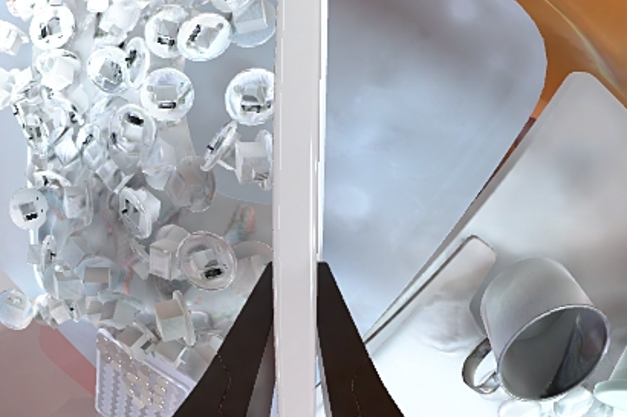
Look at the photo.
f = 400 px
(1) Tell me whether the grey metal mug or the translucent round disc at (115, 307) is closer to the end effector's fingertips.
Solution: The translucent round disc
